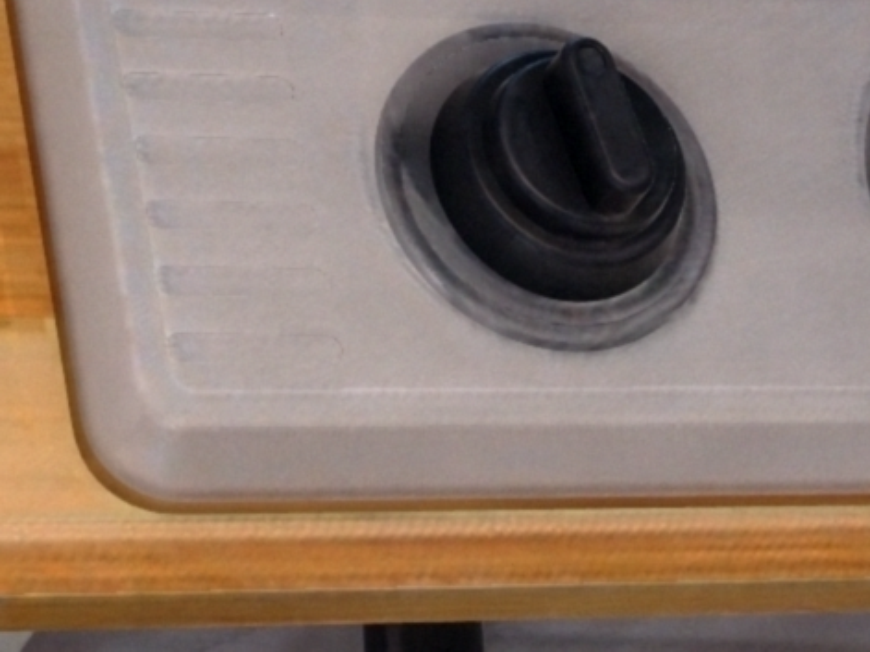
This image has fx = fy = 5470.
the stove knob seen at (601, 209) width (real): 0.03 m
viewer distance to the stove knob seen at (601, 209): 0.72 m
